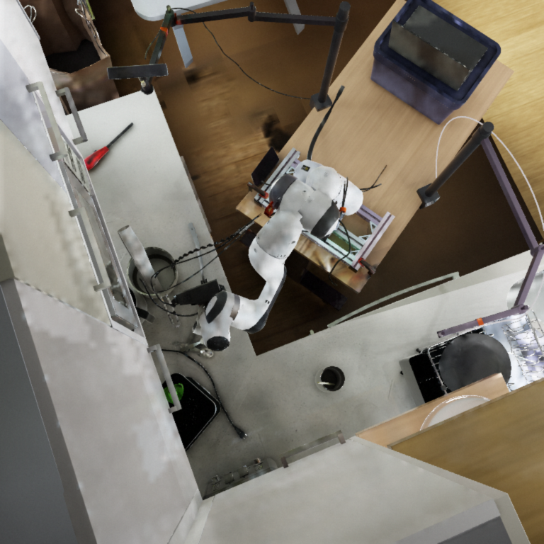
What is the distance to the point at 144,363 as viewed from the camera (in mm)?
1375

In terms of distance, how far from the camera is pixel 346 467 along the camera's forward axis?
1.150m

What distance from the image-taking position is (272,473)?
4.784 feet

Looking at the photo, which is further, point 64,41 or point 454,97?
point 64,41

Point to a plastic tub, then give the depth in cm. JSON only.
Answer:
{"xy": [426, 89], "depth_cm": 224.5}

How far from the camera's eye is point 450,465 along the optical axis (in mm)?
1152

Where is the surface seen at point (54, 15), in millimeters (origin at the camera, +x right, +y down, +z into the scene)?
(-924, -1090, 2460)

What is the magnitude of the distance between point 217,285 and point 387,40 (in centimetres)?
120.7

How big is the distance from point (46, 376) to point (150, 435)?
51.0 cm

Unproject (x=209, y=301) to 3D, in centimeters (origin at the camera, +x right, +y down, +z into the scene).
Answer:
(-19.3, 9.1, 178.1)

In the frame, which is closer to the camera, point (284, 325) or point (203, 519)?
point (203, 519)

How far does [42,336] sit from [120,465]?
0.793 ft

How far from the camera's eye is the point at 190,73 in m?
3.276

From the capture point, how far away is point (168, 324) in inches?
81.31

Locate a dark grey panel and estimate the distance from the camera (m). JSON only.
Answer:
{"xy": [423, 34], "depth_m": 2.248}

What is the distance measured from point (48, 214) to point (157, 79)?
2.526m

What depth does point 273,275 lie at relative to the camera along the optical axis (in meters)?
1.675

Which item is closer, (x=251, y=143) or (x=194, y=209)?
(x=194, y=209)

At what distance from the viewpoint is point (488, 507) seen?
63.3cm

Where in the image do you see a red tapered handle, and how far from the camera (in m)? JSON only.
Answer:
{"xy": [90, 165], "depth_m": 2.153}
